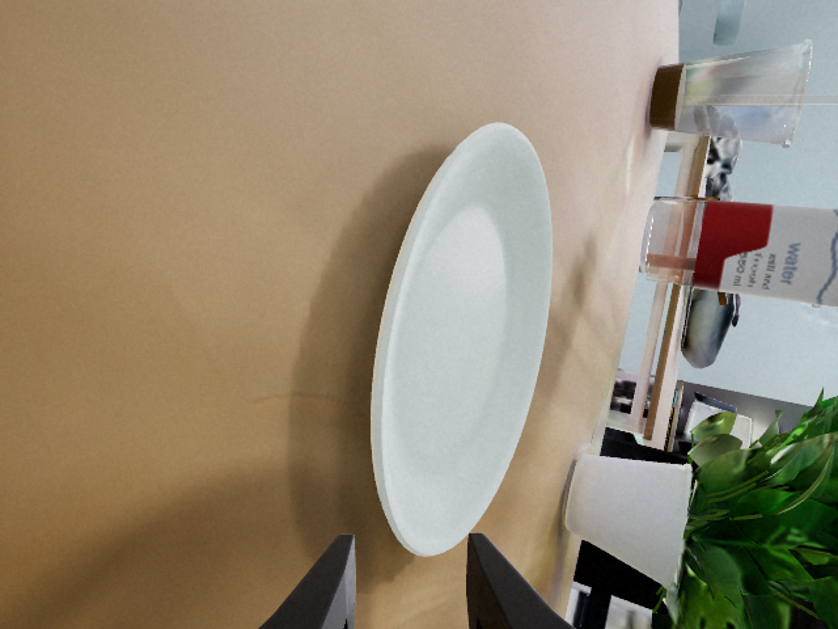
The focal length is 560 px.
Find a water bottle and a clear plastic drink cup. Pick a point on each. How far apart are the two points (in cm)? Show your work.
Water bottle: pixel (804, 257), depth ≈ 34.4 cm
Clear plastic drink cup: pixel (684, 98), depth ≈ 52.9 cm
Difference in the image plane ≈ 17.0 cm
Depth difference = 52.9 - 34.4 = 18.5 cm
Distance = √(difference in the image plane² + depth difference²) = √(17.0² + 18.5²) = 25.1 cm
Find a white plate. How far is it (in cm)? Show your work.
Pixel: (440, 329)
Edge pixels: (418, 555), (504, 123)
Apparent size = √((504 - 418)² + (555 - 123)²) = 440 px
Real size ≈ 14.3 cm
Distance = focal length × real size / apparent size = 560 × 14.3 / 440 = 18.2 cm
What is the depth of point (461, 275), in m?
0.20
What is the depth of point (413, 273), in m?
0.17
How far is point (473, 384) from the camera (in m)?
0.23
